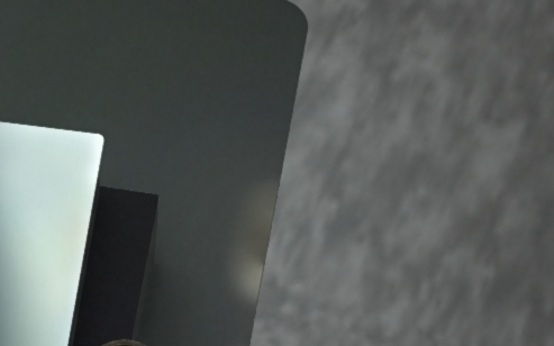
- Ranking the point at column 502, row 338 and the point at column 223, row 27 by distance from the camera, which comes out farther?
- the point at column 502, row 338
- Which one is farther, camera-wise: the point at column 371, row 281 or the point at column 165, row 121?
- the point at column 371, row 281
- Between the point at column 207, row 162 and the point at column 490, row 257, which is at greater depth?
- the point at column 490, row 257
